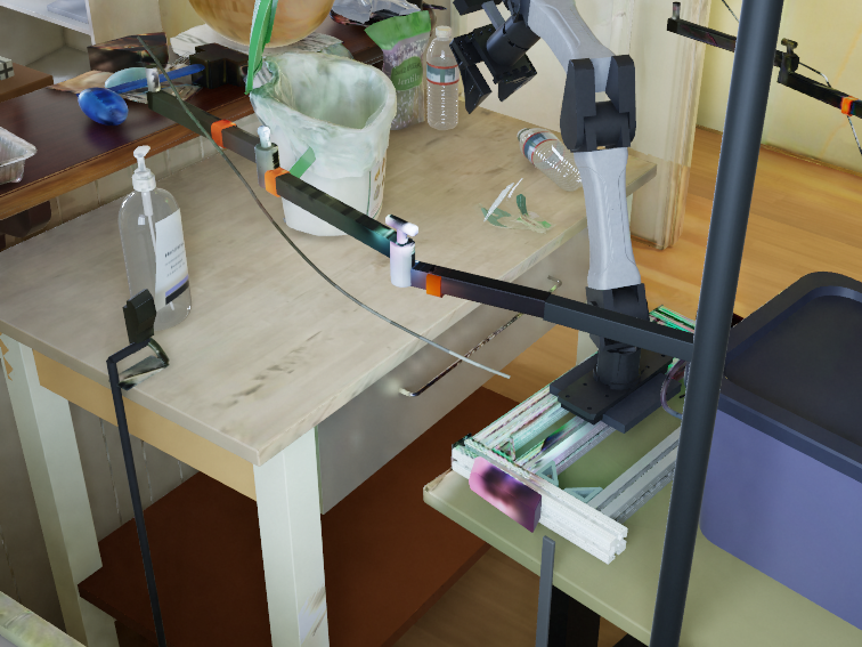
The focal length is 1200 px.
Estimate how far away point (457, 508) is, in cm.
160.7
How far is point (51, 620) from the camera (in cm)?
223.6
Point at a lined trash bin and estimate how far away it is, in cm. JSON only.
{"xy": [303, 87], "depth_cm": 197.7}
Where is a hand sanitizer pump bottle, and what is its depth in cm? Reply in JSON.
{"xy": [145, 244], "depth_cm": 160.6}
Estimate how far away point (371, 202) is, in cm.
192.9
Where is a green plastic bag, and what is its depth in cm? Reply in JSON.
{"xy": [406, 63], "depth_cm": 224.3}
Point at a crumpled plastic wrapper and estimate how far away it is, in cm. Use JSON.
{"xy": [521, 213], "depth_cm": 200.5}
